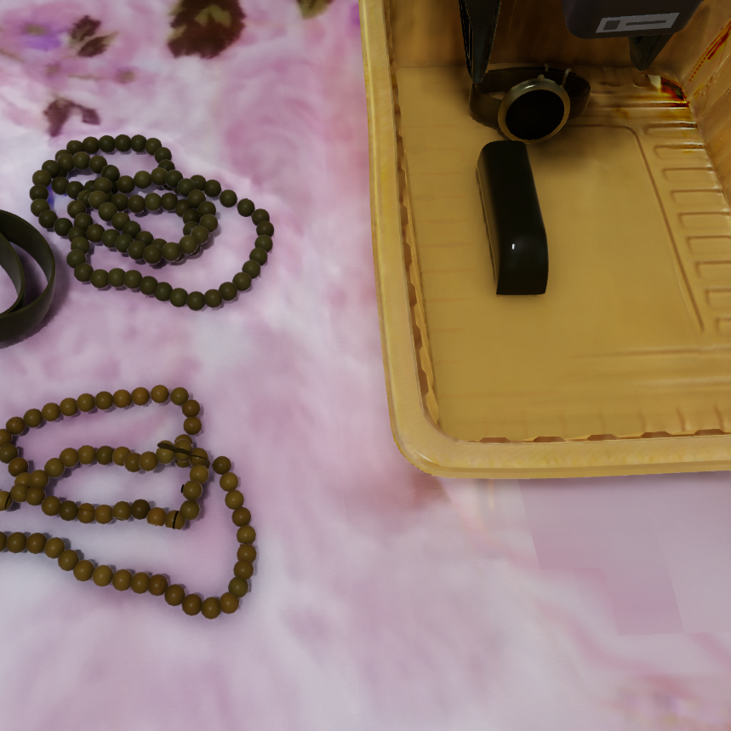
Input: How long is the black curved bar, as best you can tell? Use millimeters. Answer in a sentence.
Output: It comes to about 75 mm.
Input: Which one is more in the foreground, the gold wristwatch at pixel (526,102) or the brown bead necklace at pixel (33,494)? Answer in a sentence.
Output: The nearer one is the brown bead necklace.
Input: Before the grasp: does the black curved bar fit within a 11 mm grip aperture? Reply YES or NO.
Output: NO.
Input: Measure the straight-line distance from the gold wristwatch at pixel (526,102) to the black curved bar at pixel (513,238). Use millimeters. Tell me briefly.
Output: 82 mm
